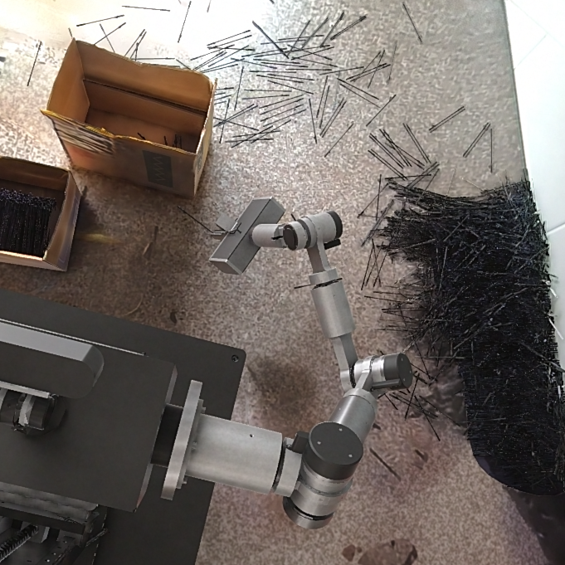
How far off is the open cardboard box seen at (x=108, y=120) from whoever took this picture, in m? A rough figure will do. 1.6
How far off is the surface at (x=345, y=297) from whoever took this picture, in m? A rough figure will do. 1.2
How far off is the surface at (x=152, y=161) from whoever took this picture, in m? A rough figure will do. 1.4
How far off is the surface at (x=216, y=41) from whoever took this picture, in m? A rough figure will do. 1.7
How far off is the surface at (x=230, y=445) from whoever took this picture, in m? A rough figure will do. 0.9
